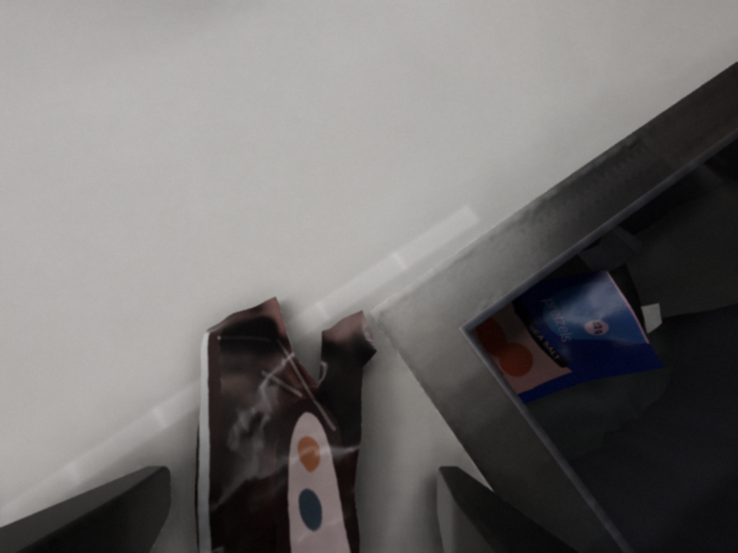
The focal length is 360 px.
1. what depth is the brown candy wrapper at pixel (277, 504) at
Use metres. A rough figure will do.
I'd say 0.07 m.
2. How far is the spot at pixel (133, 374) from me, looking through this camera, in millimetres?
87 mm from the camera.
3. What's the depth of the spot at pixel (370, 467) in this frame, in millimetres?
The depth is 83 mm.
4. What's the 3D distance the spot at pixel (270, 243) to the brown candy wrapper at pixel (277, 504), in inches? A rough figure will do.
Looks like 2 in.
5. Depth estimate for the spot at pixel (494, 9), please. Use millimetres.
Looks like 113 mm.
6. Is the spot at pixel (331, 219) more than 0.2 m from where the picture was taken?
nope
